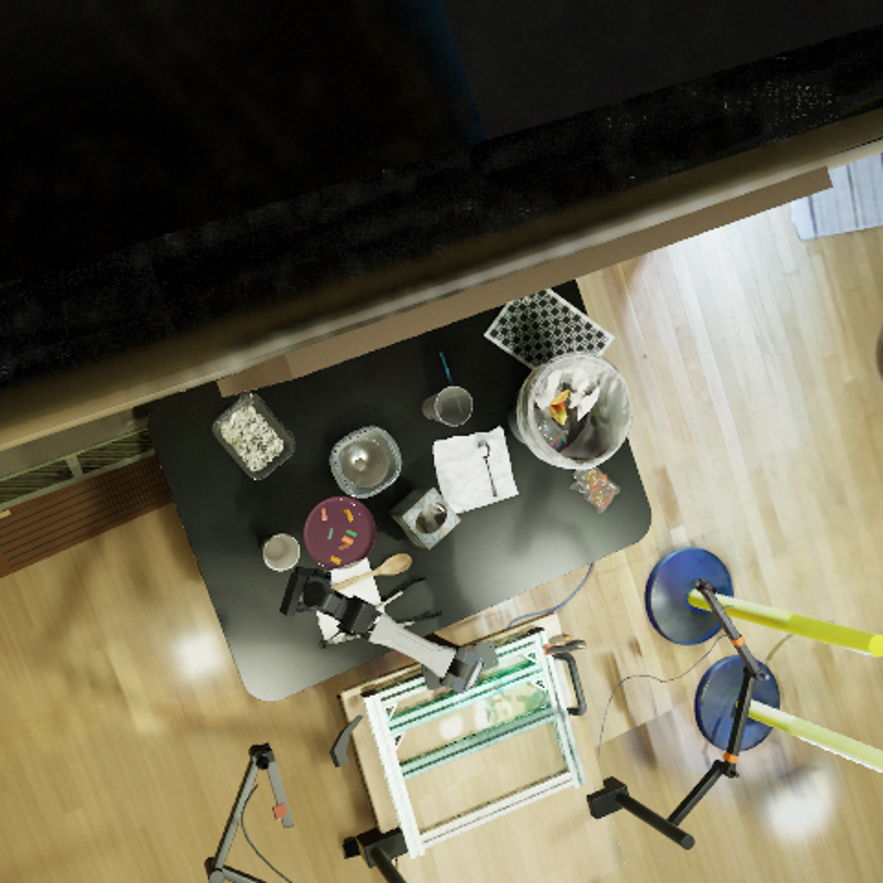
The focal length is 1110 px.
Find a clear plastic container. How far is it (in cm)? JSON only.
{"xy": [251, 398], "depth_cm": 268.5}
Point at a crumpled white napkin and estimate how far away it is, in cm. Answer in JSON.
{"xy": [449, 457], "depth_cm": 290.3}
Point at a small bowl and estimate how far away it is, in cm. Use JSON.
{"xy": [368, 464], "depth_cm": 283.2}
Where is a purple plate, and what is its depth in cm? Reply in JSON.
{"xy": [319, 527], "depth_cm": 279.8}
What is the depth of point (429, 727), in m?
2.838
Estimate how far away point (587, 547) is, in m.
3.032
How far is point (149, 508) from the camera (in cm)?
338.0
